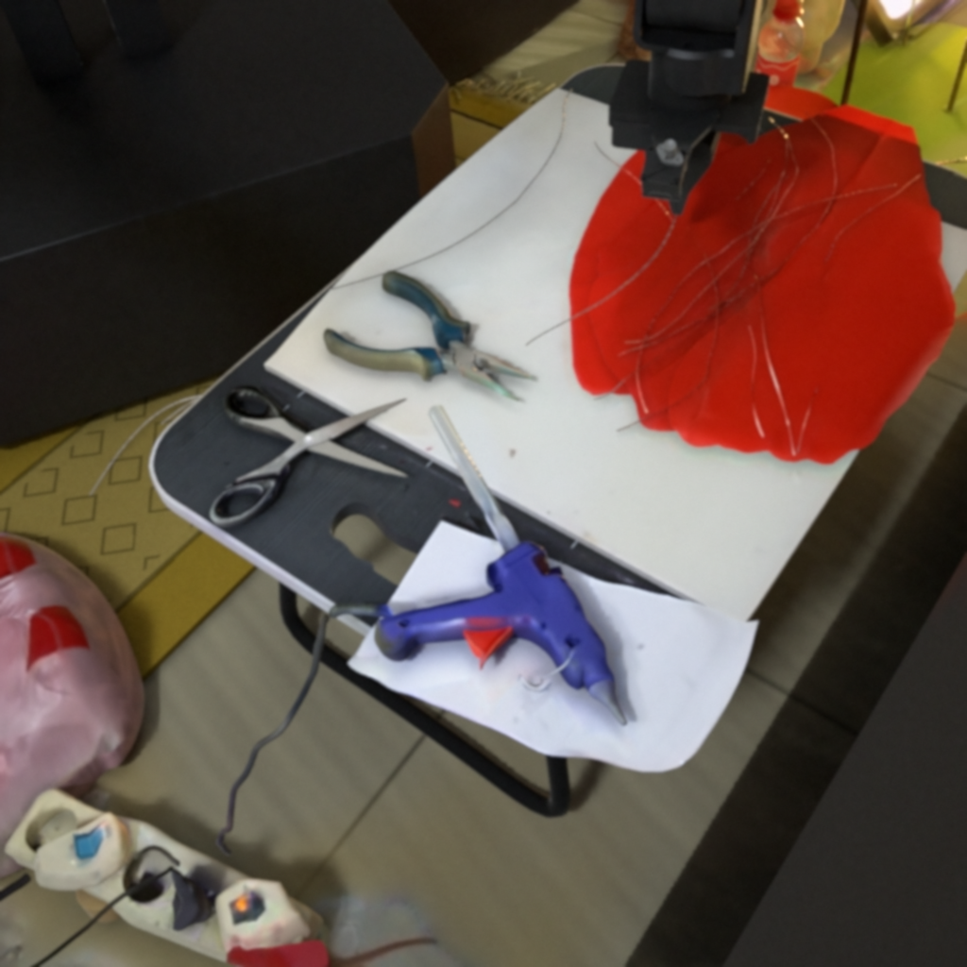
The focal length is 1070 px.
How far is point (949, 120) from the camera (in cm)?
132.8
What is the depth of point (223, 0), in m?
1.170
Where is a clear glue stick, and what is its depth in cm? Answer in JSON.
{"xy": [449, 441], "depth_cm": 71.9}
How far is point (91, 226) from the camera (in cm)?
94.5
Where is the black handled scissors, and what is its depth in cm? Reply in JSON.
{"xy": [281, 421], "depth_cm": 75.4}
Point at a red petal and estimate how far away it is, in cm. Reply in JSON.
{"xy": [884, 319], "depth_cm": 76.8}
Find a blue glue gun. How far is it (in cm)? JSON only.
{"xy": [513, 613], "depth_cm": 62.8}
